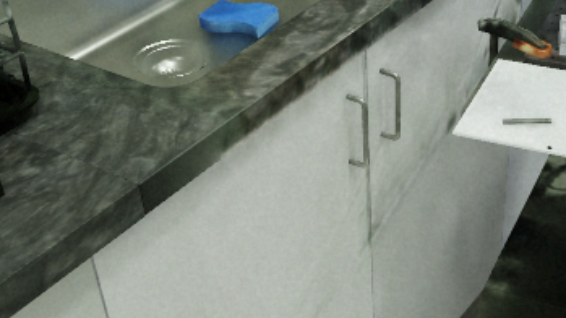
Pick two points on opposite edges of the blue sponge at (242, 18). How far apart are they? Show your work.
Physical span ~ 12.0 cm
Endpoints: (201, 14), (277, 22)
Span in pixels = sqrt((277 - 201)**2 + (22 - 14)**2) = 76 px
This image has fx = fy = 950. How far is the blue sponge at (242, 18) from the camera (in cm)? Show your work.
Depth = focal length * physical span / span in pixels = 950 * 12.0 / 76 = 150.0 cm
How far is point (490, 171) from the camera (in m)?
1.731
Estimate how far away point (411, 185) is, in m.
1.463
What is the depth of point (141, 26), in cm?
149.7
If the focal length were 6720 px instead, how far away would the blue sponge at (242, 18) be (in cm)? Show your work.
Depth = focal length * physical span / span in pixels = 6720 * 12.0 / 76 = 1061.1 cm
